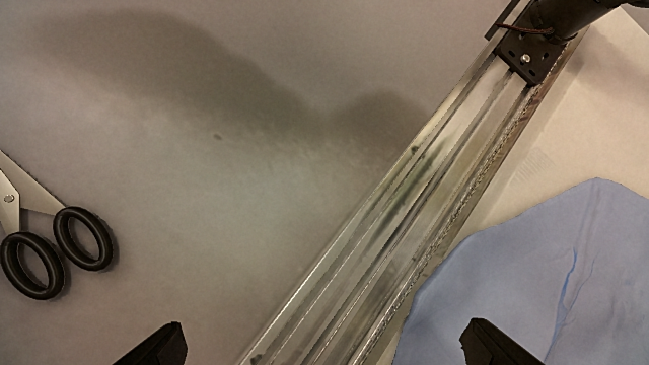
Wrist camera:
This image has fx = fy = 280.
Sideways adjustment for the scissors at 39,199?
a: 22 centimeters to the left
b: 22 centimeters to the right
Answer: a
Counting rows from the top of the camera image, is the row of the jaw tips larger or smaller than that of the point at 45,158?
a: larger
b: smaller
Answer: a
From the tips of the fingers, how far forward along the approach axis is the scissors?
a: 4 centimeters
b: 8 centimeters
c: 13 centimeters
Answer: c
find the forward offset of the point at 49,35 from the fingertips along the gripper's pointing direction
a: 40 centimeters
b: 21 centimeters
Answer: b
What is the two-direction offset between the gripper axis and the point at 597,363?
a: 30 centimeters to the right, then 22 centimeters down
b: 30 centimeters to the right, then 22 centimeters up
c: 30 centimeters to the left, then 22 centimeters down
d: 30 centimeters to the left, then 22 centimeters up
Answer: a
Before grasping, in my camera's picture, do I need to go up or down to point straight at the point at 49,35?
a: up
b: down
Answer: a
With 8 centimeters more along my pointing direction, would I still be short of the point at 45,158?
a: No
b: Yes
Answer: b
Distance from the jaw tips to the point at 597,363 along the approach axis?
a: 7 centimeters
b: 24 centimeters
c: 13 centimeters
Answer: c
